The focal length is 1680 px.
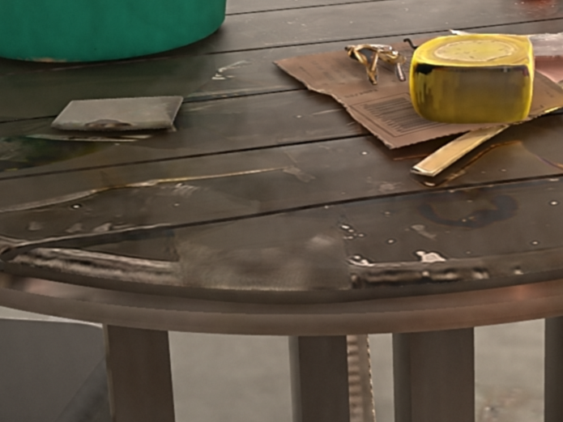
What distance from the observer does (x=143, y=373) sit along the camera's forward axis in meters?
1.196

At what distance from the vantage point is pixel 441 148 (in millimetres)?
975

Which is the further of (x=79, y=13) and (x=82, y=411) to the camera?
(x=82, y=411)

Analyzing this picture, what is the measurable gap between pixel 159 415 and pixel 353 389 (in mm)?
817

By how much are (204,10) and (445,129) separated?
0.288 meters

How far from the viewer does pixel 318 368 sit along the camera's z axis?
4.653ft

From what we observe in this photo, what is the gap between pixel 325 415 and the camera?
1.436 meters

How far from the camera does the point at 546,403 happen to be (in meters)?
1.321

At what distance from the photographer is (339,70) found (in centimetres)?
113.6

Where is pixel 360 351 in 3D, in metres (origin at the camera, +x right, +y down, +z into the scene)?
(0.095, 0.167, 2.007)

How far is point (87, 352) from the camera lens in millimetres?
1536

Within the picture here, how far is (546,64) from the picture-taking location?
3.726 ft

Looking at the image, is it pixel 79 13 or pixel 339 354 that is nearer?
pixel 79 13

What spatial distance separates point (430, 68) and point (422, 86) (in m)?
0.013

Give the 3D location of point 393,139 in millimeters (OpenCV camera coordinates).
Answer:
(66, -42, 991)

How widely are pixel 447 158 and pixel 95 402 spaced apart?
1.967ft

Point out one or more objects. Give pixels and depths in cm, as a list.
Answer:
- yellow tape measure (443, 78): 99.5 cm
- small grey slab (154, 107): 107.1 cm
- wooden stick (452, 151): 96.7 cm
